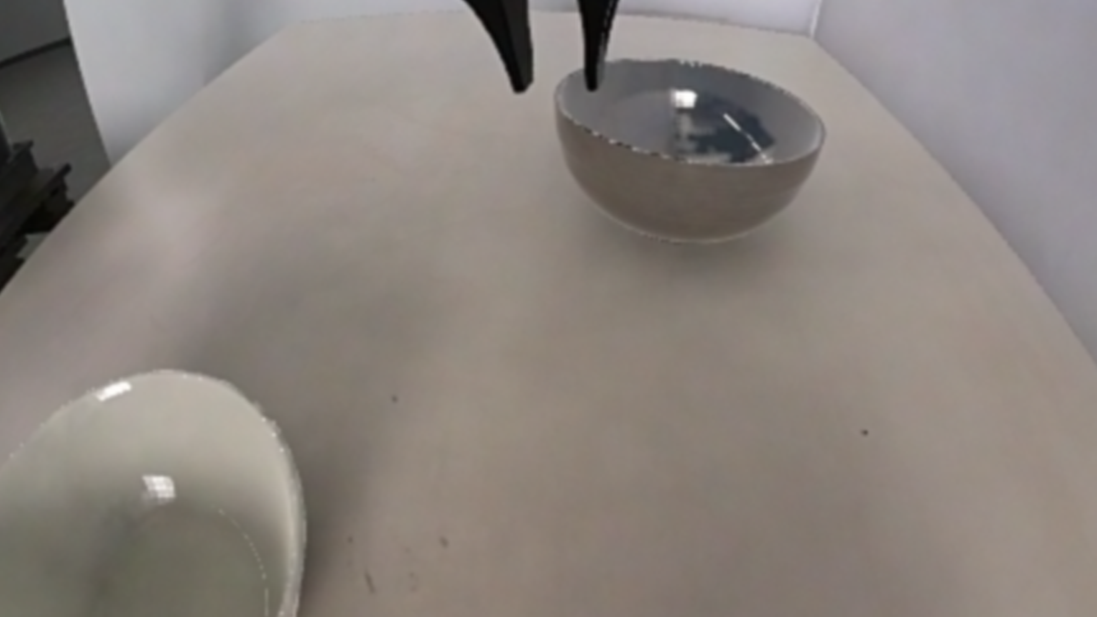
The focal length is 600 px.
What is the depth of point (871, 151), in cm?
43.8
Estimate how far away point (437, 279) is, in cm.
27.9
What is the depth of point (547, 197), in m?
0.339
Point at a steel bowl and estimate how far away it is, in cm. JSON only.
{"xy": [684, 177], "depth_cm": 24.5}
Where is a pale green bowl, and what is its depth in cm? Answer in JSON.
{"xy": [90, 546], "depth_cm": 14.2}
